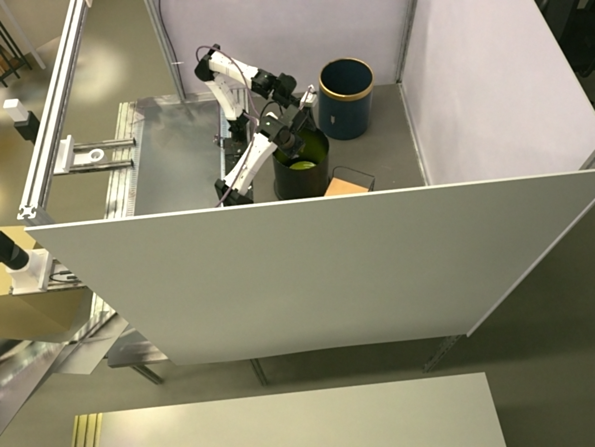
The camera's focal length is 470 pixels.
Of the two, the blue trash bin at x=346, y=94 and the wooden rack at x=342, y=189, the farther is the blue trash bin.
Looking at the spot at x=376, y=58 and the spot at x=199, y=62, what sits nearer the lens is the spot at x=199, y=62.
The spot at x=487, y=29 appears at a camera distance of 1.29 m.
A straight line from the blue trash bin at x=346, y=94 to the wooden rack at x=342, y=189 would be 0.62 m long.
